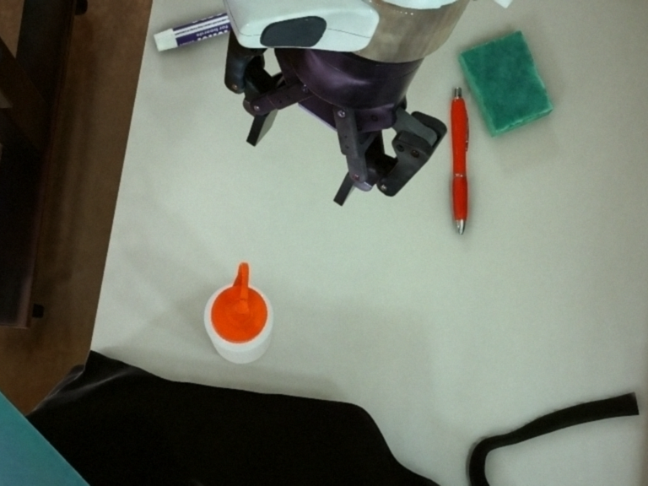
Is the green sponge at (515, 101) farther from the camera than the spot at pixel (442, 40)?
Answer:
yes
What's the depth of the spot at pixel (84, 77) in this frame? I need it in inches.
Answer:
approx. 70.1 inches
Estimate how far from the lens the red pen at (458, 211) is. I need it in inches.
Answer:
approx. 38.5 inches
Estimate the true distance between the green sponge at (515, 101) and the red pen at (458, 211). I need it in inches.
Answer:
approx. 4.5 inches
